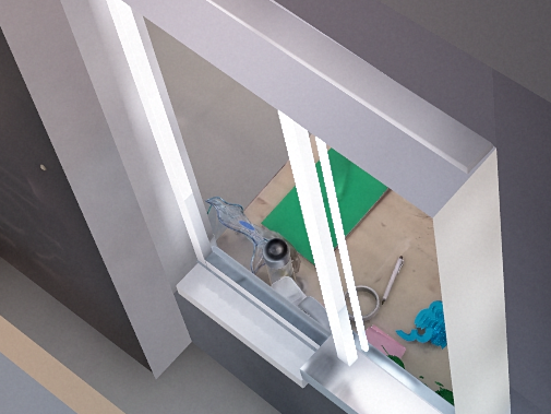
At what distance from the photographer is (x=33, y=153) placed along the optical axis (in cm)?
422.8

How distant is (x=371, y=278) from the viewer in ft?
14.139

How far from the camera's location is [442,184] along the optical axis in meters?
2.713

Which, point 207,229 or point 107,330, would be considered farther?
point 107,330

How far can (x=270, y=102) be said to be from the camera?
284.0 cm

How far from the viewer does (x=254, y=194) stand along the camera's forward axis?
533.4cm

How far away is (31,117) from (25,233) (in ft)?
3.036

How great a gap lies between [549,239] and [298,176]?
609mm

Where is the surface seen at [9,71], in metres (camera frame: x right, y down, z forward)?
(-0.588, -0.299, 3.873)

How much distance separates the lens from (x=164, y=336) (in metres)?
4.947

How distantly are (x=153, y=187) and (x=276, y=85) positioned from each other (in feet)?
3.386

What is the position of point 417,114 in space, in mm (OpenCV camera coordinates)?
(225, -147, 2769)

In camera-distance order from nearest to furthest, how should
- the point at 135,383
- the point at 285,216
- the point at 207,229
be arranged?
the point at 207,229 < the point at 285,216 < the point at 135,383

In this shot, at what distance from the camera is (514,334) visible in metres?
3.237

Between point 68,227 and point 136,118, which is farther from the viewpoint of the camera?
point 68,227

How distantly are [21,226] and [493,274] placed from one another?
2.131 meters

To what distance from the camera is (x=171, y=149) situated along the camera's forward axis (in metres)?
3.752

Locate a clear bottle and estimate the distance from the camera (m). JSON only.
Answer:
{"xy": [277, 274], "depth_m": 4.195}
